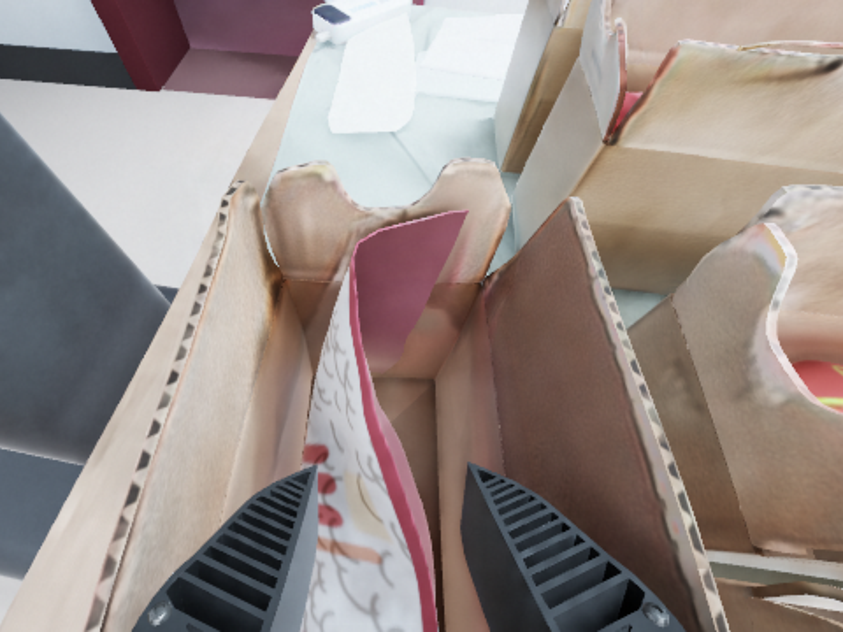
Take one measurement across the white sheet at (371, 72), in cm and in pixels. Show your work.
True span ≈ 10.1 cm
Edges: (341, 72), (415, 72)
Span in pixels = 415 − 341 = 74 px
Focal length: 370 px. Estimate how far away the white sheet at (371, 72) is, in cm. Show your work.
Distance from the camera = focal length × true span ÷ span in pixels = 370 × 10.1 ÷ 74 = 50.5 cm
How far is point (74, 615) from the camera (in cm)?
22.7
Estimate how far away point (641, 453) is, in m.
0.09
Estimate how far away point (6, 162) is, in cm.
22.1
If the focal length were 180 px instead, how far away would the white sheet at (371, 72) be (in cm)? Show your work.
Distance from the camera = focal length × true span ÷ span in pixels = 180 × 10.1 ÷ 74 = 24.6 cm
